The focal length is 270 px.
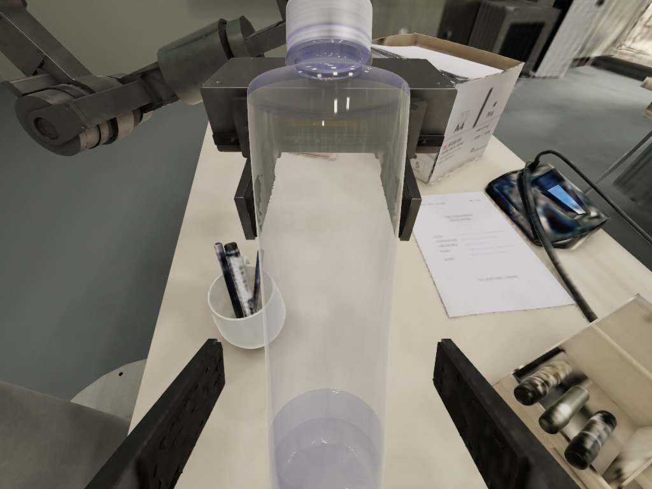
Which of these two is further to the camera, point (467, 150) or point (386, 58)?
point (467, 150)

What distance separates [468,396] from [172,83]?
43.9cm

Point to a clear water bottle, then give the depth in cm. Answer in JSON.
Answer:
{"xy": [320, 122], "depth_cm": 8.1}

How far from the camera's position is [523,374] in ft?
1.100

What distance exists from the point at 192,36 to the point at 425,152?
32.3cm

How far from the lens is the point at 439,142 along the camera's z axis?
19.0 cm

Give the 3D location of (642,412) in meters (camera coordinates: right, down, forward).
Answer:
(0.343, 0.183, 0.293)

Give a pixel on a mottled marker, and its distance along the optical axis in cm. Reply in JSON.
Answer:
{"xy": [533, 388], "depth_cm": 28.1}

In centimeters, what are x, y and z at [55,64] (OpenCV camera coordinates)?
(-31.0, -20.6, 30.9)

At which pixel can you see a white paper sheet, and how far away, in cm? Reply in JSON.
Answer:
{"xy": [447, 239], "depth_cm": 53.3}

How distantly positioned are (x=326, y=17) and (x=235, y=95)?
0.107 m

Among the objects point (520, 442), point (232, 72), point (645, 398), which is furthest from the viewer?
point (645, 398)

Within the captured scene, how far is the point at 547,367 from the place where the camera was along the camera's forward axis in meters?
0.317

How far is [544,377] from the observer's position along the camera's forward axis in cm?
29.7

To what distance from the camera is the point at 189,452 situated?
9.1 centimetres

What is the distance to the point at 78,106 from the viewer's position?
28.8 centimetres

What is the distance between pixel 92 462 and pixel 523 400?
716 millimetres

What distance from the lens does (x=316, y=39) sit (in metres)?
0.090

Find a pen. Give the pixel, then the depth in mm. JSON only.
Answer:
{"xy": [238, 270], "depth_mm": 346}

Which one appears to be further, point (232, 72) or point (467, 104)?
point (467, 104)

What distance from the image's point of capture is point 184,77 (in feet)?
1.116
